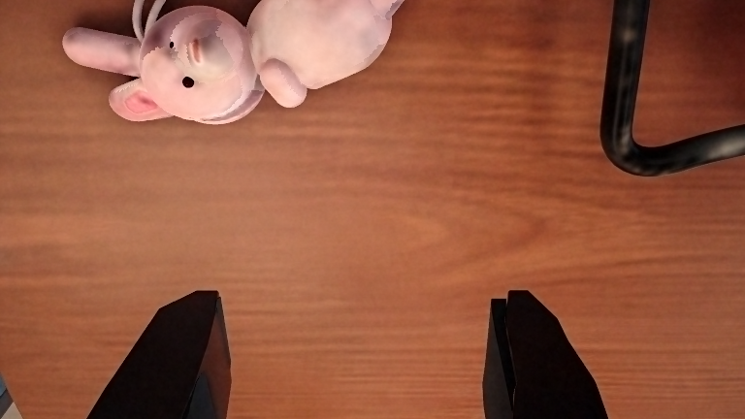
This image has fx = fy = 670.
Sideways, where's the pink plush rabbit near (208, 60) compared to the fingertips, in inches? Approximately 1.5 inches to the left.
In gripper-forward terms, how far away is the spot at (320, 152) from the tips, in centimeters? Still 9.7 centimeters.
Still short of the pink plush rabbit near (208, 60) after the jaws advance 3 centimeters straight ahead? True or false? true
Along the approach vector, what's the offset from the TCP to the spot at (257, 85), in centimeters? That'd be 8.2 centimeters.
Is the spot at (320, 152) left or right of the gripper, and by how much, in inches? 0.6 inches to the left.
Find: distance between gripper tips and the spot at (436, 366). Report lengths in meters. Looks like 0.155 meters.
